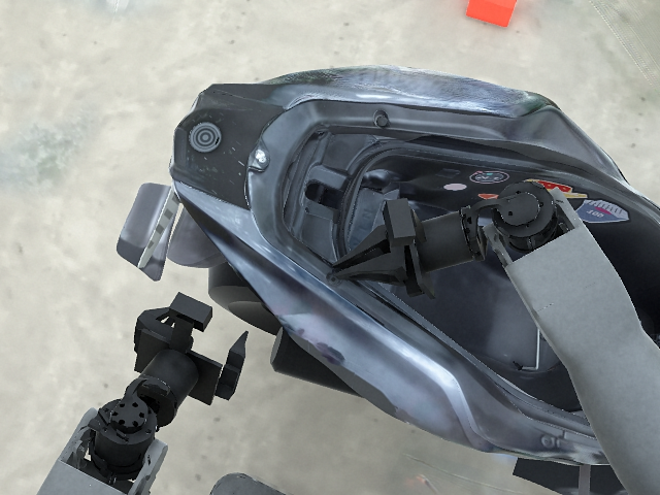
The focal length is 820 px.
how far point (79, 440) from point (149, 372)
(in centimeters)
~10.9 cm
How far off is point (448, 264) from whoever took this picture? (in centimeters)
~89.7 cm
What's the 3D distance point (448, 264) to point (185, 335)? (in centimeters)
~30.0 cm
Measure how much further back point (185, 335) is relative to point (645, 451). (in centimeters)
~14.7 cm
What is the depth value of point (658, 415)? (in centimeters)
~76.1 cm
